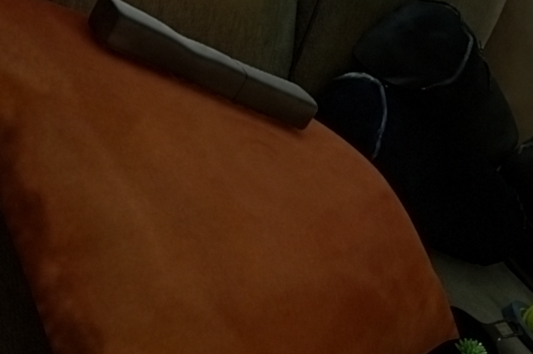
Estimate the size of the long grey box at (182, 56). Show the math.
Real size ≈ 19.3 cm
Endpoints: (91, 12), (312, 119)
Apparent size = √((312 - 91)² + (119 - 12)²) = 246 px
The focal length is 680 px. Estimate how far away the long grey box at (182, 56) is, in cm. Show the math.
Distance = focal length × real size / apparent size = 680 × 19.3 / 246 = 53.3 cm
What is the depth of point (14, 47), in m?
0.41
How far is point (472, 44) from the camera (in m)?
0.85
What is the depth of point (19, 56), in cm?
40.4
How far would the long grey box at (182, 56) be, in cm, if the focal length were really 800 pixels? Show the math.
Distance = focal length × real size / apparent size = 800 × 19.3 / 246 = 62.8 cm
